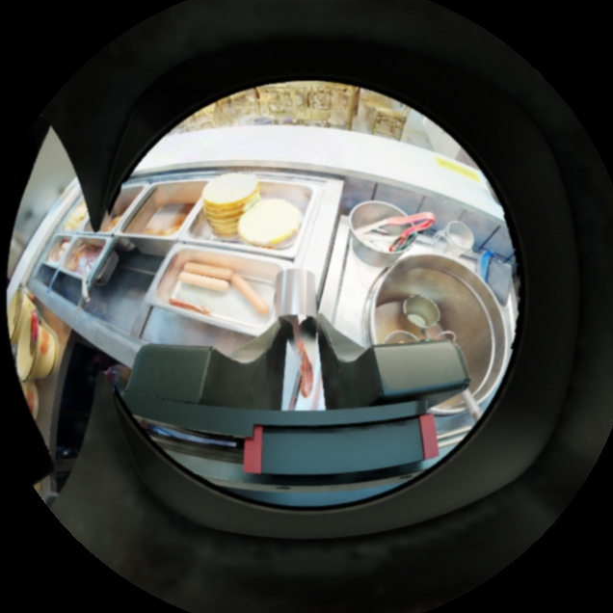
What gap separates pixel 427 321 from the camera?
76.5 centimetres

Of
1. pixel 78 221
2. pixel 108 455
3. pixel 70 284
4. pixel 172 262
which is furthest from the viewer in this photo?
pixel 70 284

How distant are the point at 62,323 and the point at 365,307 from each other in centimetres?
108.9

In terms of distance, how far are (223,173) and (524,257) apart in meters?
0.784

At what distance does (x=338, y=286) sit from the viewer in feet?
1.798

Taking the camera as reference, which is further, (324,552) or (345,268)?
(345,268)

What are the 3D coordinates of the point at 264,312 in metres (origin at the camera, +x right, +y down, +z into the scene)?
(-0.089, 0.013, 0.474)

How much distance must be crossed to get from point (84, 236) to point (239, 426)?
1053mm

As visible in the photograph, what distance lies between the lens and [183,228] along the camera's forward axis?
52.3 cm

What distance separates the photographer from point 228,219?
20.72 inches

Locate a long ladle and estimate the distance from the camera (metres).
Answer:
(419,319), 0.784 metres

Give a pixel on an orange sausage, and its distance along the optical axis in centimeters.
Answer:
(254, 298), 47.9 centimeters

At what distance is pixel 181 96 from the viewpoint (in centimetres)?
0.9

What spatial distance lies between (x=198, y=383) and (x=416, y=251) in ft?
2.248

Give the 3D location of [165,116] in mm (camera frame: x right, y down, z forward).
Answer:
(-10, -13, 9)

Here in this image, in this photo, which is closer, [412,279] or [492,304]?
[492,304]

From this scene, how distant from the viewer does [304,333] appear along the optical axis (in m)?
0.098

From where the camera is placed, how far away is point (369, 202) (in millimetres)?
550

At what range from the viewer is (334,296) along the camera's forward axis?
53.6cm
